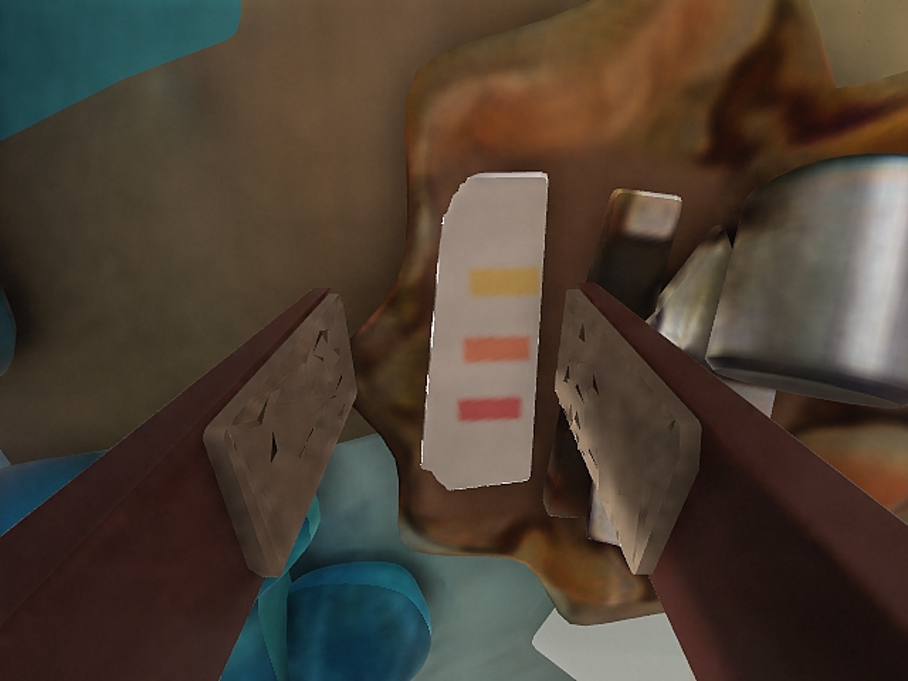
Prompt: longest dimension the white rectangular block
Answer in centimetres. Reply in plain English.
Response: Best guess, 7.6 centimetres.

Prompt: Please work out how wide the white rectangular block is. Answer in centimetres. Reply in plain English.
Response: Around 2.5 centimetres across.

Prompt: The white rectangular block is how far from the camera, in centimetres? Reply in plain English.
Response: It's 8.2 centimetres away.

